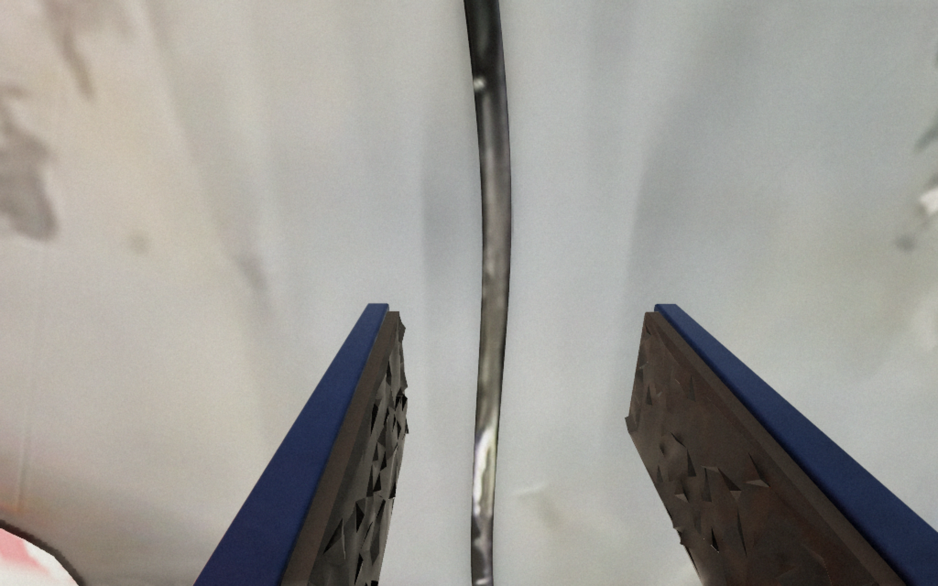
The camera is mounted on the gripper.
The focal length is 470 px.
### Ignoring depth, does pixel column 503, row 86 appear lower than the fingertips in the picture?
Nope.

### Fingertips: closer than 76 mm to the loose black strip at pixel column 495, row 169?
yep

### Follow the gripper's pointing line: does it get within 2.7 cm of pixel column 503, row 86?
nope

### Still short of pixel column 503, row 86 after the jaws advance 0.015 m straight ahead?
yep

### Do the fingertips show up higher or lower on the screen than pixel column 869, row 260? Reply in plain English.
The fingertips are lower in the image.

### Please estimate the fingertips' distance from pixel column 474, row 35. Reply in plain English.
The Euclidean distance from the gripper fingertips to pixel column 474, row 35 is 7 cm.

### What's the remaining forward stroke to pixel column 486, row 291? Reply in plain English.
The approach-axis offset between the TCP and pixel column 486, row 291 is 3 cm.

